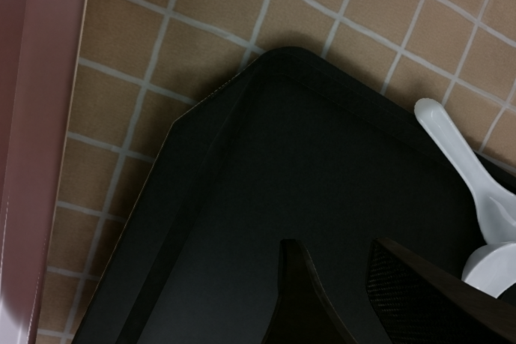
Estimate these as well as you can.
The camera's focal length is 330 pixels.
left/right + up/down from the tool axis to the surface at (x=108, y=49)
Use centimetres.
left by 9.9cm, then up by 7.2cm

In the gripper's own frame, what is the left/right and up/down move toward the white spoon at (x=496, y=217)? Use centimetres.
right by 16.1cm, then down by 4.5cm

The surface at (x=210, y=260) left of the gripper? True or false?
true

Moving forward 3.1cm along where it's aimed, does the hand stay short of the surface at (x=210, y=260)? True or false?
true

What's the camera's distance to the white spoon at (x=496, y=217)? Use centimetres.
roughly 24.2cm

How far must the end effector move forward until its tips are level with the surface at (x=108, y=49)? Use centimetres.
roughly 8.3cm

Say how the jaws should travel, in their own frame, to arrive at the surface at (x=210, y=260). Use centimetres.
left by 4.7cm, then down by 5.1cm, then forward by 7.2cm

